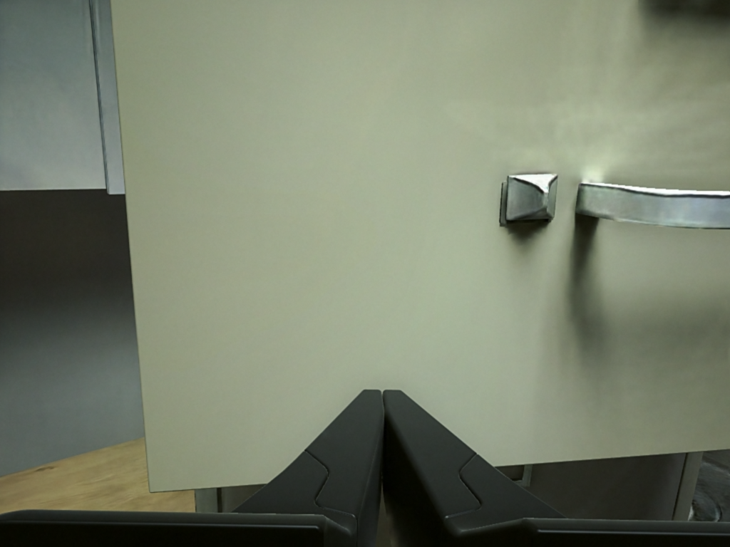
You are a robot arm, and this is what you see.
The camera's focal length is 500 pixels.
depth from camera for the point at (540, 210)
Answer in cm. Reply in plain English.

Close to 13.9 cm.

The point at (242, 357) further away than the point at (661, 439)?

no

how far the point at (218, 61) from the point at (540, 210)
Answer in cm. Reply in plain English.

Just about 9.4 cm.

